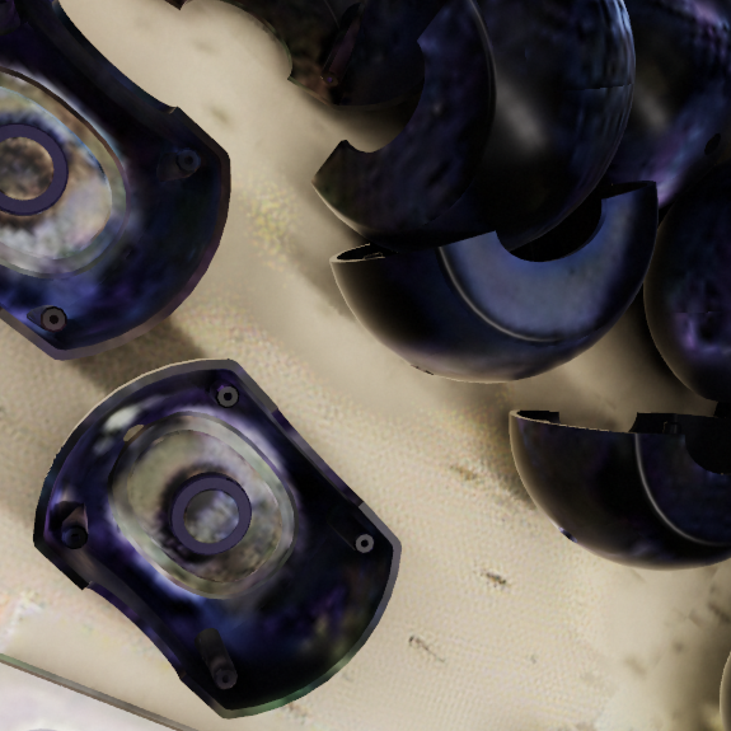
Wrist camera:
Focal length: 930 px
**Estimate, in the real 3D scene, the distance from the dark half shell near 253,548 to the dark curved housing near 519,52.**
135 millimeters

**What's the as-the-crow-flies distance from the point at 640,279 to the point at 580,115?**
50 millimeters

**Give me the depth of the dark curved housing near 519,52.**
187 millimeters

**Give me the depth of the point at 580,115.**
196 millimeters

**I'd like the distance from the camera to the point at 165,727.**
240 millimeters

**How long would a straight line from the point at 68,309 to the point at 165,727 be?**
112 millimeters

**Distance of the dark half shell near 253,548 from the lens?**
239 millimeters

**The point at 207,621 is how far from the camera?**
238 millimeters

